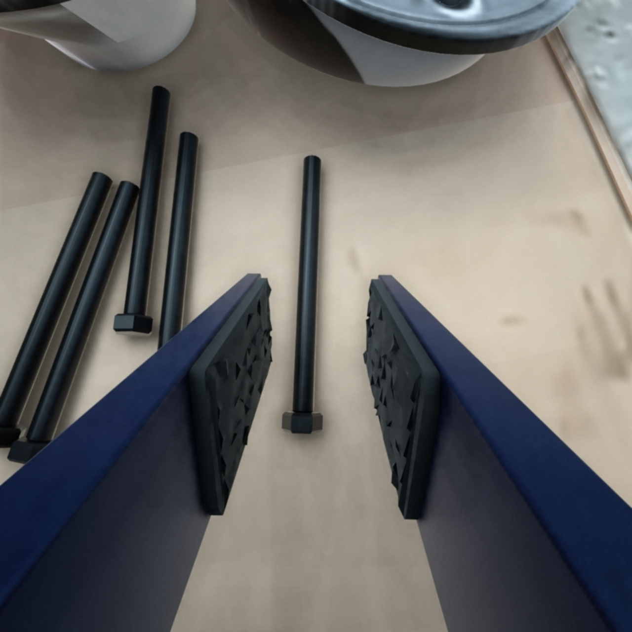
The camera is separated from pixel (294, 35) by 0.107 metres.
Of pixel (392, 33) and the long black bolt at (309, 264), the one sitting further away is the long black bolt at (309, 264).
In this photo, of pixel (430, 359) and pixel (31, 240), the one closer to the camera is pixel (430, 359).
Pixel (275, 480) appears at a camera distance of 0.108 metres.
Between pixel (269, 512) and pixel (5, 178), the one more in the foreground is pixel (269, 512).
A string stretched from pixel (275, 480) to the long black bolt at (309, 264) would measure 0.072 metres.
